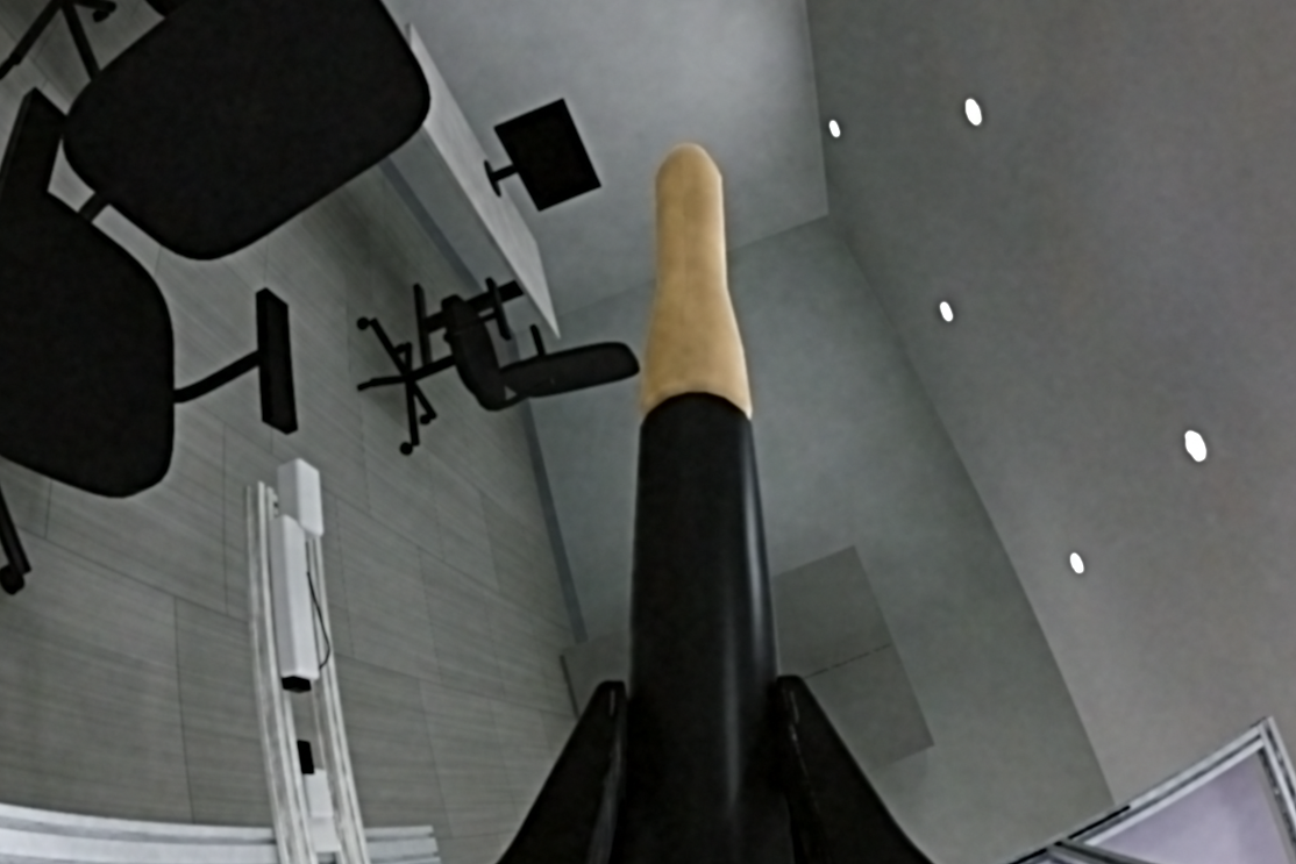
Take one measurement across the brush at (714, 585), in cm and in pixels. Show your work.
True size ≈ 2.0 cm
Opposite edges: (630, 585), (771, 585)
Size in pixels = 771 - 630 = 141 px
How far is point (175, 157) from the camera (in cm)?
100.1
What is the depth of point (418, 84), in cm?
115.5
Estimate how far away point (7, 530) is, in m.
0.99
